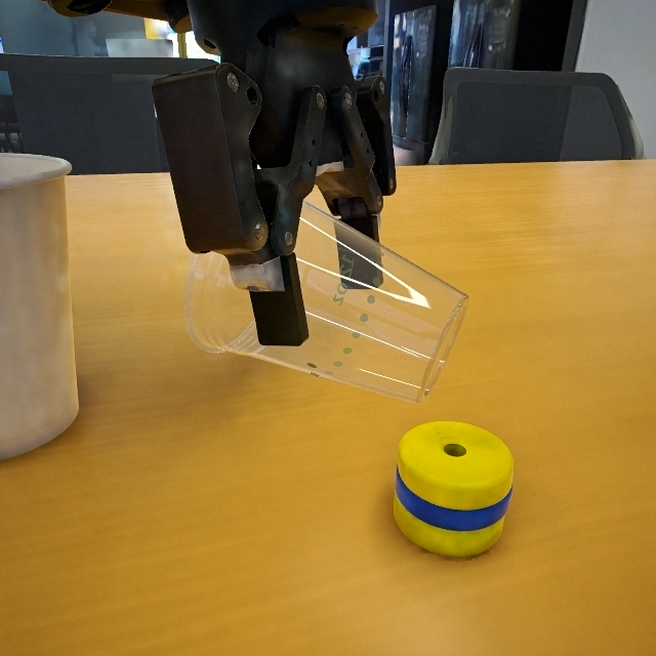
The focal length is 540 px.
1. Between the blue disc at (438, 513) and the spot at pixel (71, 557), how far is it?
That's roughly 0.117m.
2. Give the depth of the spot at pixel (129, 401) relative to the camera.
0.257m.
3. Q: distance between the spot at pixel (29, 331) and the yellow disc at (451, 452)?
Looks like 0.160m.
4. Judging from the image, how far is the spot at pixel (285, 401) from the spot at pixel (129, 401)?
I get 0.073m.
5. What is the depth value of the blue disc at (438, 513)?
I'd estimate 0.169m.
